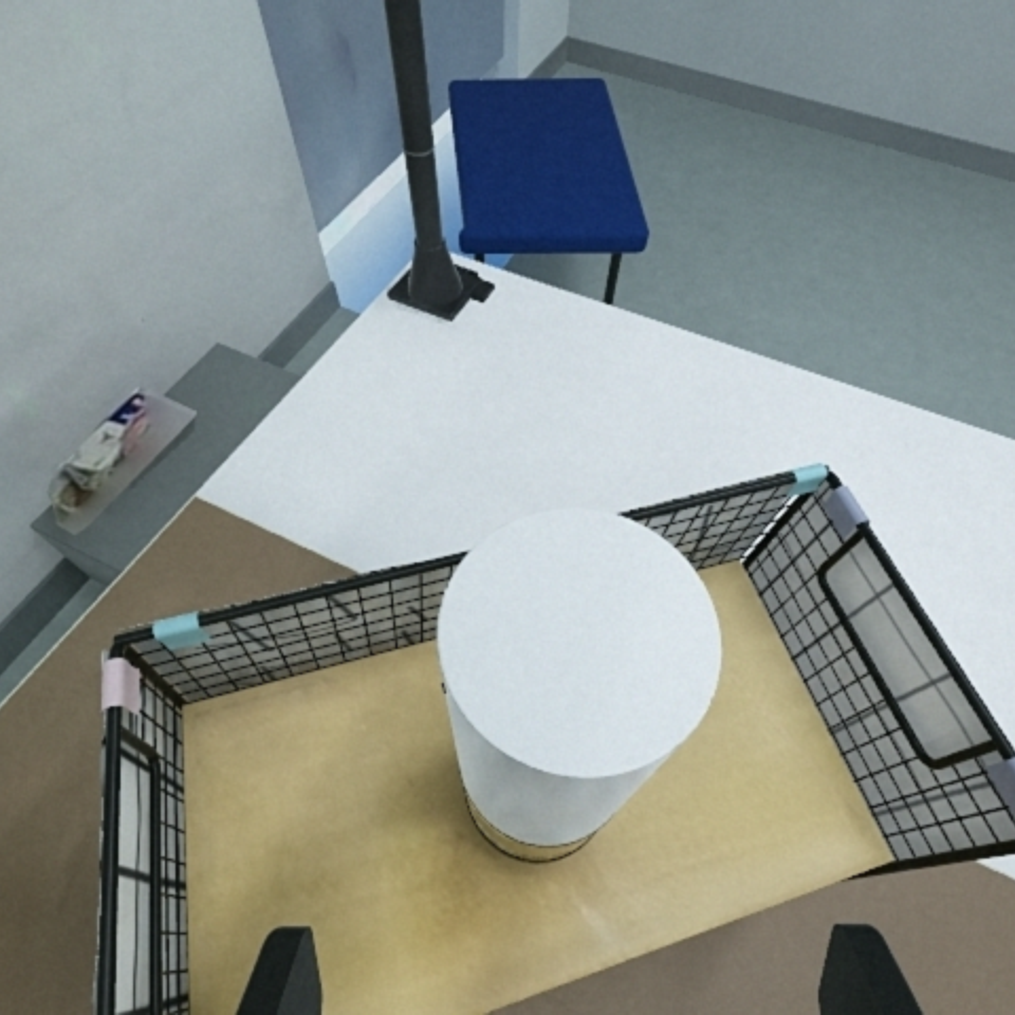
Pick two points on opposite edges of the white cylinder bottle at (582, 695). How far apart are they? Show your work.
Real size ≈ 5.4 cm
Edges: (454, 573), (657, 767)
Size in pixels = √((657 - 454)² + (767 - 573)²) = 281 px
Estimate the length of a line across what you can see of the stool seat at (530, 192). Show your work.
Real size ≈ 36.0 cm
Edges: (461, 198), (636, 185)
Size in pixels = √((636 - 461)² + (198 - 185)²) = 175 px
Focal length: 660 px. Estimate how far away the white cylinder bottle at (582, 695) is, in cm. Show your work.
Distance from the camera = focal length · real size / size in pixels = 660 · 5.4 / 281 = 12.7 cm
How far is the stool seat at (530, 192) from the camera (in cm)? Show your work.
Distance from the camera = focal length · real size / size in pixels = 660 · 36.0 / 175 = 135.8 cm
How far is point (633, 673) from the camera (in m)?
0.13
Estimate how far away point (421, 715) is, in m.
0.30
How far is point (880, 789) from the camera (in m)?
0.30
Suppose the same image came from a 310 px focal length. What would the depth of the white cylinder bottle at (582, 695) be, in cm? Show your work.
Distance from the camera = focal length · real size / size in pixels = 310 · 5.4 / 281 = 6.0 cm
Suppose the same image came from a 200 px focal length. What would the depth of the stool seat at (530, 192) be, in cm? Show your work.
Distance from the camera = focal length · real size / size in pixels = 200 · 36.0 / 175 = 41.1 cm
